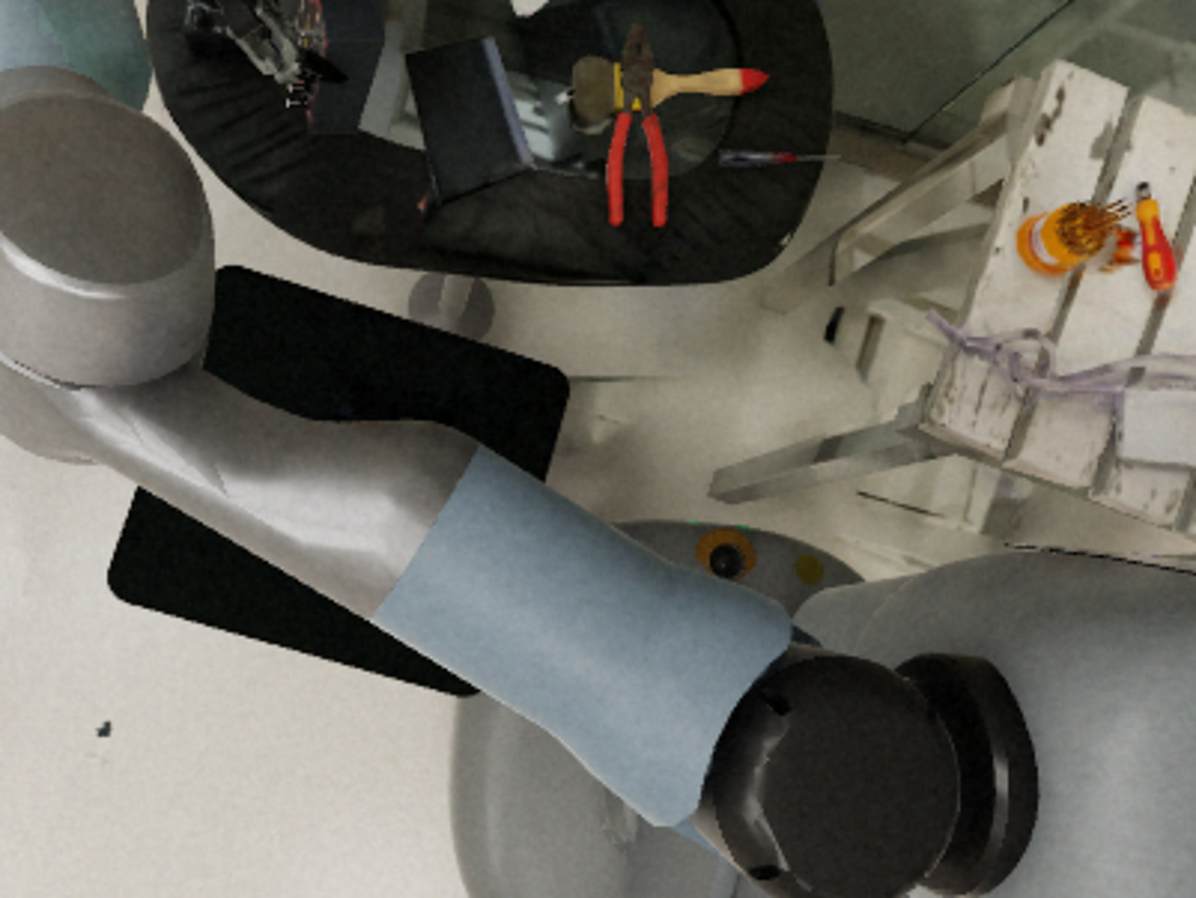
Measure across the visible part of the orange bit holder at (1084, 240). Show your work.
True size ≈ 4.9 cm
Opposite edges: (1067, 203), (1093, 255)
Size in pixels = √((1093 − 1067)² + (255 − 203)²) = 58 px
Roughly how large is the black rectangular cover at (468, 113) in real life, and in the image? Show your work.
True size ≈ 14.4 cm
Opposite edges: (451, 44), (486, 187)
Size in pixels = √((486 − 451)² + (187 − 44)²) = 147 px
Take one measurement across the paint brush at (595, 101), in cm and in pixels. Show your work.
True size ≈ 7.8 cm
Opposite edges: (595, 57), (595, 134)
Size in pixels = 134 − 57 = 77 px
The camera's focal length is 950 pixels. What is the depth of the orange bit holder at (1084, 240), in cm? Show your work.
Depth = focal length × true size / size in pixels = 950 × 4.9 / 58 = 80.3 cm
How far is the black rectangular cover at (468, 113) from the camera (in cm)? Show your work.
Depth = focal length × true size / size in pixels = 950 × 14.4 / 147 = 93.1 cm
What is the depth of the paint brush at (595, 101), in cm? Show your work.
Depth = focal length × true size / size in pixels = 950 × 7.8 / 77 = 96.2 cm
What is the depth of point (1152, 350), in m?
0.816
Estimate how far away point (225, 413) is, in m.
0.373
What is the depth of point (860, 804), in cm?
35.7
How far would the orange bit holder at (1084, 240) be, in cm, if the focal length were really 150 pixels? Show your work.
Depth = focal length × true size / size in pixels = 150 × 4.9 / 58 = 12.7 cm
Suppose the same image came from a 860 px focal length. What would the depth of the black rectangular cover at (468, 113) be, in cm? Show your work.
Depth = focal length × true size / size in pixels = 860 × 14.4 / 147 = 84.2 cm
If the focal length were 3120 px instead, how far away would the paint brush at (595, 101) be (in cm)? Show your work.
Depth = focal length × true size / size in pixels = 3120 × 7.8 / 77 = 316.1 cm
